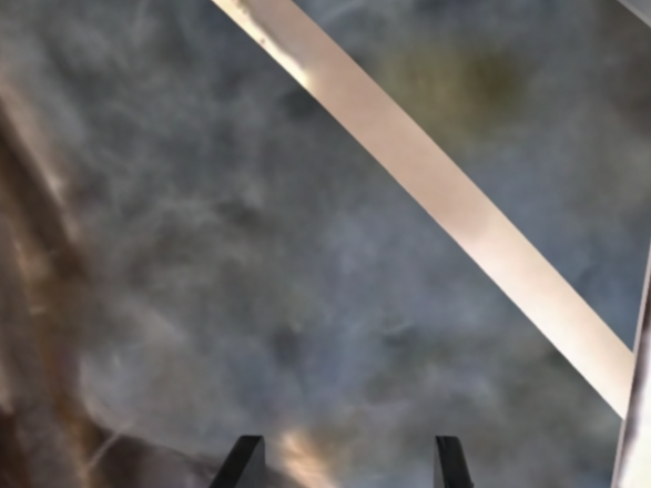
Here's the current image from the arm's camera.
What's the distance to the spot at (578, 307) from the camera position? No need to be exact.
Approximately 9 inches.
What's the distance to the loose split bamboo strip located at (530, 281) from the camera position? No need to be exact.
Approximately 9 inches.
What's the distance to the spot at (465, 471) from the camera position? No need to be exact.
Approximately 5 inches.
